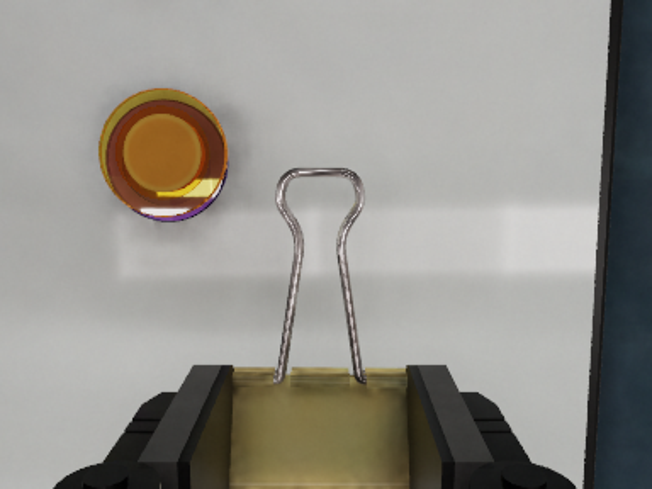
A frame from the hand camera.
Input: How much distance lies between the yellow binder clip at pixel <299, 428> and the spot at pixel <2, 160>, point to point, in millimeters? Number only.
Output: 109
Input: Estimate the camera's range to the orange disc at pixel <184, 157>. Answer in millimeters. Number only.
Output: 156
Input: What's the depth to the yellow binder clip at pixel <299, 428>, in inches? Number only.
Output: 4.6
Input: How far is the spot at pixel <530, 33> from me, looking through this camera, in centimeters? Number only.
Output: 16.4
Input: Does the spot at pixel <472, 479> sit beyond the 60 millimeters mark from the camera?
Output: Yes.
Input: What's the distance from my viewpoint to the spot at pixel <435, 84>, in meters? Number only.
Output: 0.166
